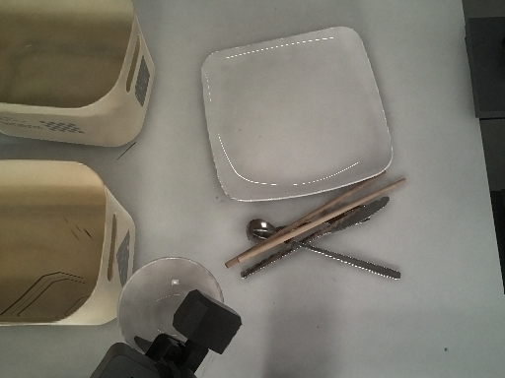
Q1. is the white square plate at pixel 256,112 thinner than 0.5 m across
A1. yes

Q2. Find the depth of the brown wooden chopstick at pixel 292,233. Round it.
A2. Depth: 0.70 m.

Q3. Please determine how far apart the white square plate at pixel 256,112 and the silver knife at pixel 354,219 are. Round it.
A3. The distance is about 0.20 m.

